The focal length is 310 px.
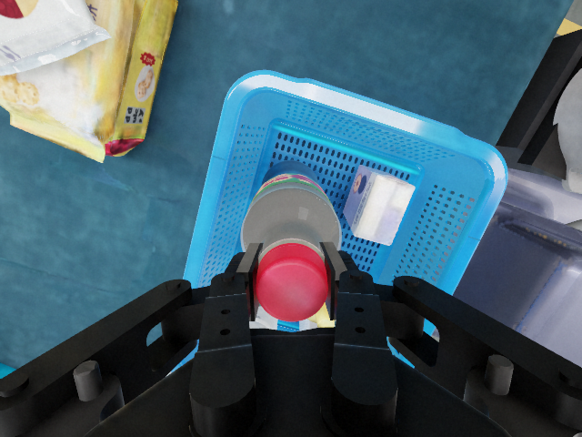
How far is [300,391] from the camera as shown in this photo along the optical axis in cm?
6.5

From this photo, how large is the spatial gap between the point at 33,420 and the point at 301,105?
0.27 m

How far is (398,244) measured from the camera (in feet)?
1.28

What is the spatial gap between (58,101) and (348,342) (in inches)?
12.10

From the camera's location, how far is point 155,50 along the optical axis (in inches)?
13.02

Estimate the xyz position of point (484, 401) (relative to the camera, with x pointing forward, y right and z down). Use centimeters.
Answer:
(7.0, 4.4, 4.1)

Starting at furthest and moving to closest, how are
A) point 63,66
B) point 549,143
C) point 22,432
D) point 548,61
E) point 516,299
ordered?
point 516,299 > point 548,61 > point 549,143 > point 63,66 > point 22,432

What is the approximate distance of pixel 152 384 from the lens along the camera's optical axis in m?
0.10

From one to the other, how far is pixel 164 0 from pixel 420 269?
391mm

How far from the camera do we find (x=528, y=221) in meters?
0.52

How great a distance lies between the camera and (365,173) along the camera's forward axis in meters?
0.34

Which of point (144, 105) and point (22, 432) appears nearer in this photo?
point (22, 432)

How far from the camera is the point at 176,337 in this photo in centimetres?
10.8

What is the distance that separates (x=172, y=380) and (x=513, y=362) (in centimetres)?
7.8

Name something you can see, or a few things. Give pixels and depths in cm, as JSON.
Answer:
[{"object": "blue plastic basket", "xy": [418, 147], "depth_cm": 30.6}]

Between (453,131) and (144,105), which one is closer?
(453,131)

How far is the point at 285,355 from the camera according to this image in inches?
2.99

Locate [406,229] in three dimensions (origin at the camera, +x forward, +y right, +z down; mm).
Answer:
(384, 143, 14)
